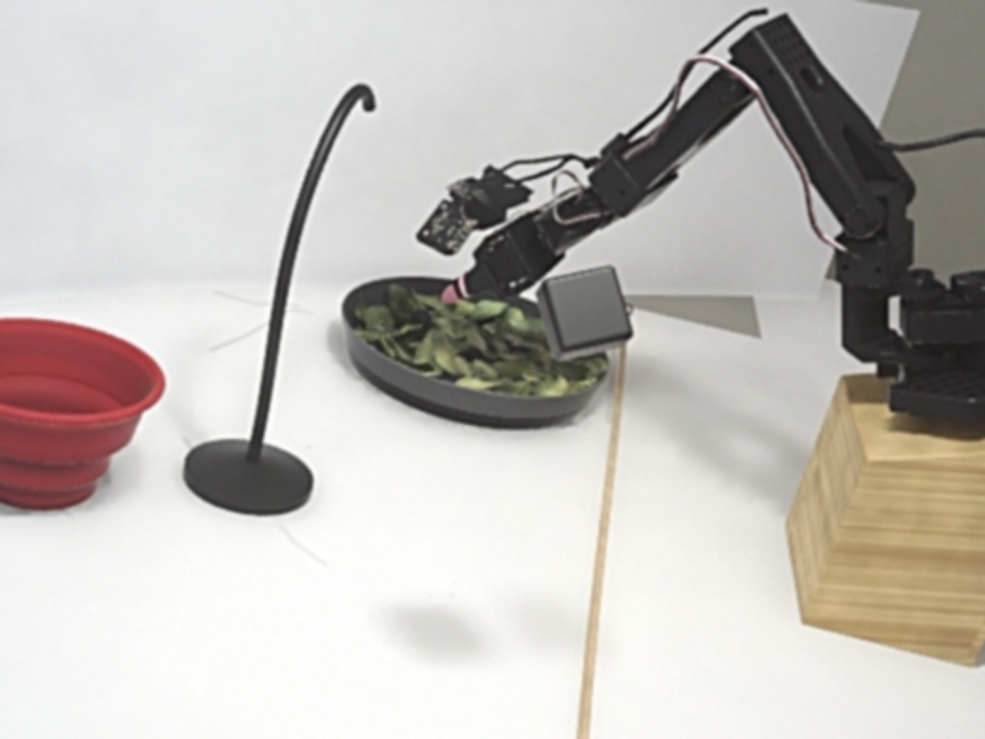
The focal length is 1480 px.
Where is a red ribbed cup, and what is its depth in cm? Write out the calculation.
Pixel: (17, 396)
Edges: (24, 317), (94, 492)
Span in the image = sqrt((94 - 24)^2 + (492 - 317)^2) = 188 px
Real span ≈ 12.1 cm
Depth = focal length * real span / span in the image = 1480 * 12.1 / 188 = 95.3 cm
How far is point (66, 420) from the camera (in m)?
0.81
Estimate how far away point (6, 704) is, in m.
0.72
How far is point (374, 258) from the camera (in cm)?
128.0
